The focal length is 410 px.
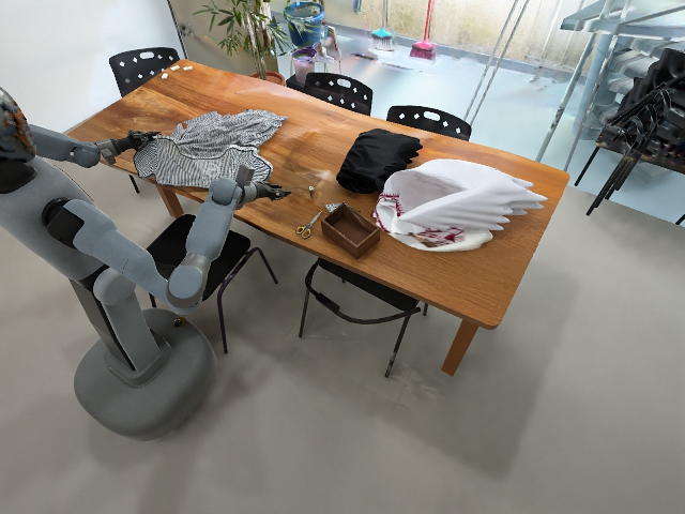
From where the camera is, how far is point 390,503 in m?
1.76

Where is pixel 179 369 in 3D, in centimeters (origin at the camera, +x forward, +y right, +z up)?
(186.1, -73.9, -51.1)

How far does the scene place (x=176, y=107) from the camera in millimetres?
2257

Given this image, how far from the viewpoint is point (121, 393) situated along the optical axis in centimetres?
179.6

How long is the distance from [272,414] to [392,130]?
5.036ft

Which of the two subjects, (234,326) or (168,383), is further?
(234,326)

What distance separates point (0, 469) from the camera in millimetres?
1868

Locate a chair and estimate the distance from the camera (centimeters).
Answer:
[228, 261], 198.5 centimeters

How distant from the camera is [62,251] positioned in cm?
122.0

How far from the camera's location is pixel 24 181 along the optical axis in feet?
3.58

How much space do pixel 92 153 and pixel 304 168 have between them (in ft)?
2.86

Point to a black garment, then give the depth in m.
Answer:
(386,152), 1.803 m

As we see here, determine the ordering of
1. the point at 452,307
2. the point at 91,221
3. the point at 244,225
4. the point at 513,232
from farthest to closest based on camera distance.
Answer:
the point at 244,225 > the point at 513,232 > the point at 452,307 > the point at 91,221

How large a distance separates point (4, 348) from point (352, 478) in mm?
1982

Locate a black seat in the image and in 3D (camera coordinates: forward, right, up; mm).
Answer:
[374, 287], at (1880, 144, -139)

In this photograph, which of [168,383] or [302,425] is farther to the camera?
[302,425]

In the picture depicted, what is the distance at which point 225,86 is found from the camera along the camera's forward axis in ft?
7.83

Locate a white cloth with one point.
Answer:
(429,208)

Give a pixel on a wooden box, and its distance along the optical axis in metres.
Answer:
(343, 229), 1.691 metres

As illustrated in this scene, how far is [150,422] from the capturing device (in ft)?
5.75

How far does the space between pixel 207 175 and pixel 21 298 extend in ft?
5.07

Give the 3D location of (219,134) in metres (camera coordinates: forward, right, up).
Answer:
(2.081, -0.620, 0.620)
